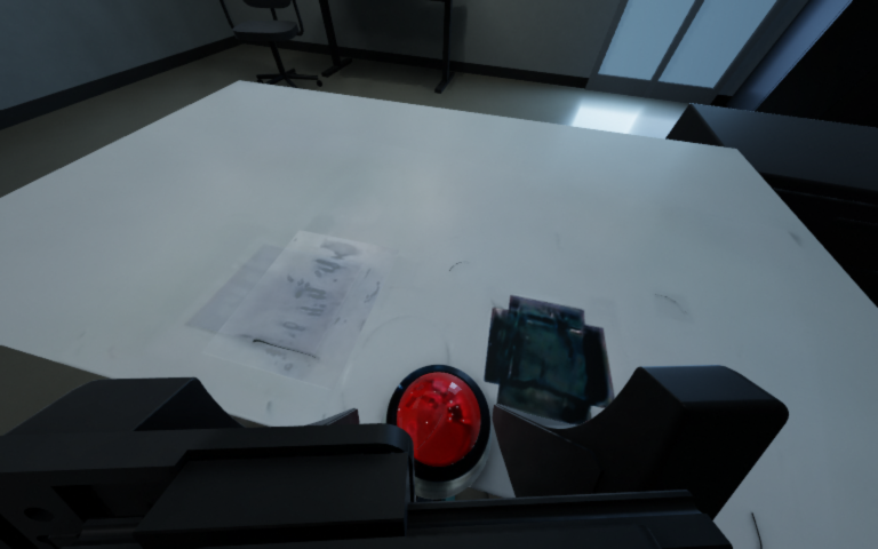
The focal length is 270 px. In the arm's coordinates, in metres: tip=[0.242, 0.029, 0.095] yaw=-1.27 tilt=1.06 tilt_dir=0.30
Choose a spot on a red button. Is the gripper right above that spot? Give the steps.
Red button: pixel (460, 429)
Where the gripper would land: (426, 435)
Offset right in the picture ~ 0.029 m
Offset up in the picture ~ 0.003 m
Picture right, in the arm's axes = (cos(yaw), sin(yaw)) = (cos(-1.27), sin(-1.27)) = (0.296, -0.955)
Picture up, in the arm's axes = (-sin(yaw), cos(yaw)) = (0.955, 0.296)
Move = offset right * picture right + offset up * picture up = 0.029 * (0.296, -0.955) + 0.003 * (0.955, 0.296) = (0.011, -0.027) m
Goal = tip + move = (0.242, 0.029) + (0.011, -0.027) = (0.253, 0.002) m
Length of the move = sqrt(0.011**2 + (-0.027)**2) = 0.029 m
Lined up (within 0.02 m)? 0.029 >= 0.02, so no
